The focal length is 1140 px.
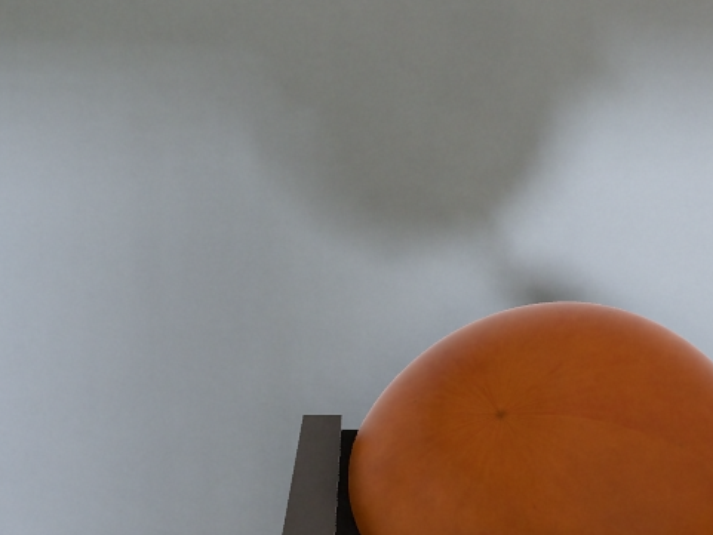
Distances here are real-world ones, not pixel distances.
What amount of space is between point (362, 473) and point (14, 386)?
0.283ft

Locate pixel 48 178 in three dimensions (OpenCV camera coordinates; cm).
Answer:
(-4.7, -1.4, 17.6)

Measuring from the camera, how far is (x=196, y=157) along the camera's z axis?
0.175m

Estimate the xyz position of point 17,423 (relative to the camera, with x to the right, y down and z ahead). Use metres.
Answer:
(-0.053, 0.024, 0.180)

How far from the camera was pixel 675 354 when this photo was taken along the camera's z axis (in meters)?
0.109

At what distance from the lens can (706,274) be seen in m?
0.174

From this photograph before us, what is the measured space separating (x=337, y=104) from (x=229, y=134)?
0.017m

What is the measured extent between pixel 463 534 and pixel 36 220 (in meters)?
0.101

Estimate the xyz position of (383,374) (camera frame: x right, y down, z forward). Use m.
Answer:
(0.004, 0.017, 0.177)

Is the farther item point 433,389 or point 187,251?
point 187,251

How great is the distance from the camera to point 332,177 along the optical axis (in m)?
0.174

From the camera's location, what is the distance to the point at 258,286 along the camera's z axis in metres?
0.176

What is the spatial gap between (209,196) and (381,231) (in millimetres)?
27

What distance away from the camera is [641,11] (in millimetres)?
170

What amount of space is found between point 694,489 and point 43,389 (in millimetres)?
112

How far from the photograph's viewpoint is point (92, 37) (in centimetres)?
17.3

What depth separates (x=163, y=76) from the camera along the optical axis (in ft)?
0.569

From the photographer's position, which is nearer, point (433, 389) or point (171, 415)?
point (433, 389)

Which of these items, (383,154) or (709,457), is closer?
(709,457)

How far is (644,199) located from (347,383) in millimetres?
54

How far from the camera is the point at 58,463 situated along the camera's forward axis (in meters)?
0.180
